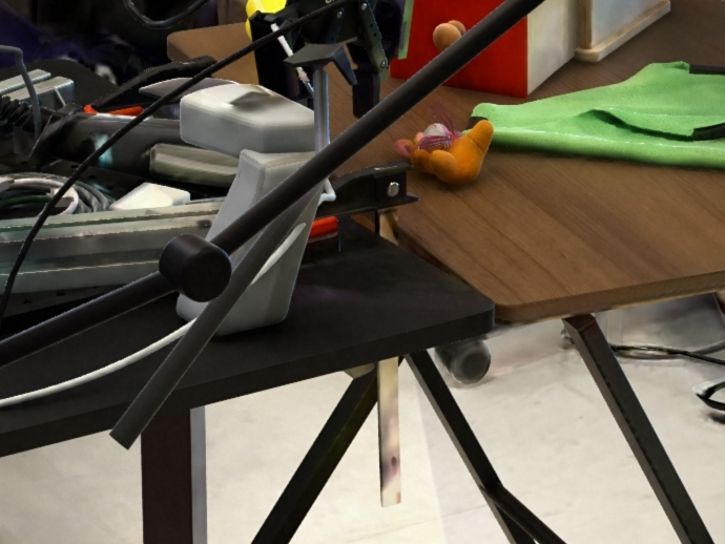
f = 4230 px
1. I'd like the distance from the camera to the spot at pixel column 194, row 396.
~8.8 feet
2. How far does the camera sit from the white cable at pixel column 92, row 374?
~8.8 feet
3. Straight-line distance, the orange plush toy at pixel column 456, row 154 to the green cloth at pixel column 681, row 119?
~0.6 feet
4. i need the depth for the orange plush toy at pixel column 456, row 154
~10.0 feet
